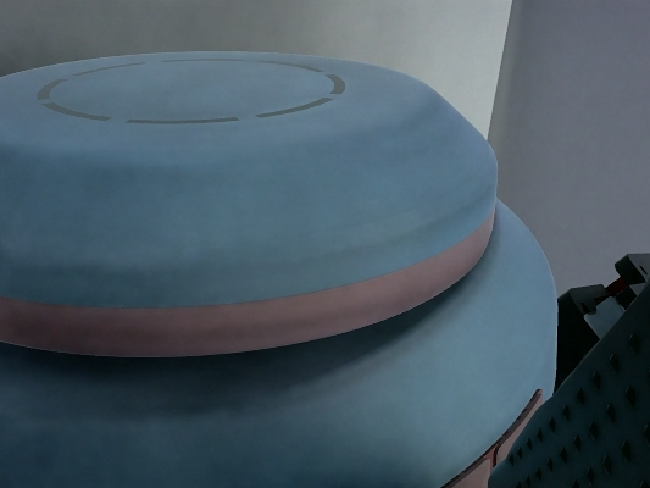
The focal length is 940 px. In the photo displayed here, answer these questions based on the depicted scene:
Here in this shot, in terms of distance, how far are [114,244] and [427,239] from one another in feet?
0.089

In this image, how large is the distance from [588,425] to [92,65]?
8.2 cm

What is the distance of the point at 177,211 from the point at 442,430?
0.031 m

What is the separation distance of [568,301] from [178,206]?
0.118 meters

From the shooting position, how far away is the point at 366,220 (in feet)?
0.258

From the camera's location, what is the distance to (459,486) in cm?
8.4

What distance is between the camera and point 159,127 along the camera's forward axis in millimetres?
85

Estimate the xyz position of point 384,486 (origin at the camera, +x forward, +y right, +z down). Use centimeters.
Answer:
(8.0, 0.5, 2.1)

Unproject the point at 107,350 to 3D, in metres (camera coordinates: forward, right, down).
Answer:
(0.076, -0.018, 0.009)

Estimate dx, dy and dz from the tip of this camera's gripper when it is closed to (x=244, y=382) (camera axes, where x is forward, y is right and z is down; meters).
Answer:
(0.002, 0.002, -0.004)

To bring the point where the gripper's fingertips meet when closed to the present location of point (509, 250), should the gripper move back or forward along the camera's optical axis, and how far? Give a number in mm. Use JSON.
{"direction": "forward", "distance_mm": 25}

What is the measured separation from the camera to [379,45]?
288 mm

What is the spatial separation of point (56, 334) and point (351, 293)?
24 mm

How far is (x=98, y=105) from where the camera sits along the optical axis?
93 millimetres

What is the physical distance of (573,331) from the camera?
6.94 inches

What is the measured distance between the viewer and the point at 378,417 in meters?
0.082

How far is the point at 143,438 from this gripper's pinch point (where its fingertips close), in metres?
0.006

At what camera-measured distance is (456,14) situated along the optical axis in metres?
0.375

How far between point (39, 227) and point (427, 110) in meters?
0.040

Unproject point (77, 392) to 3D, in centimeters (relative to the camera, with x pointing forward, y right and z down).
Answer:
(8.0, -2.1, 1.3)

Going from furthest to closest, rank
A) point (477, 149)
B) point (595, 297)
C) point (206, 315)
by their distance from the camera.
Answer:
1. point (595, 297)
2. point (477, 149)
3. point (206, 315)

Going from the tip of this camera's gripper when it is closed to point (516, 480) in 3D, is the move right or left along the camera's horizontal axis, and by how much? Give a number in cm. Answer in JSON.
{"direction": "right", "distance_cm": 2.3}

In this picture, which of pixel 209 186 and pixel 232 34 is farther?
pixel 232 34

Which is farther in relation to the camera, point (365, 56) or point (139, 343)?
point (365, 56)

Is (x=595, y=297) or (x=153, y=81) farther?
(x=595, y=297)

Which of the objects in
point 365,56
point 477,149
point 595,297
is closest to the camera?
point 477,149

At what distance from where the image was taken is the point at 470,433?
86 mm
